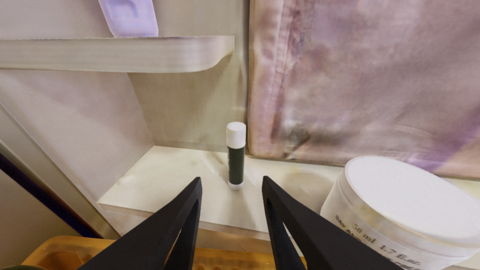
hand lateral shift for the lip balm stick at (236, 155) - Right by 0.4 cm.
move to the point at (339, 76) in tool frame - Right by 8.2 cm, up by 6.5 cm, forward by 4.6 cm.
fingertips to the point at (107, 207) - Left by 11.7 cm, down by 4.5 cm, forward by 1.4 cm.
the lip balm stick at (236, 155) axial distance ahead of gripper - 2.4 cm.
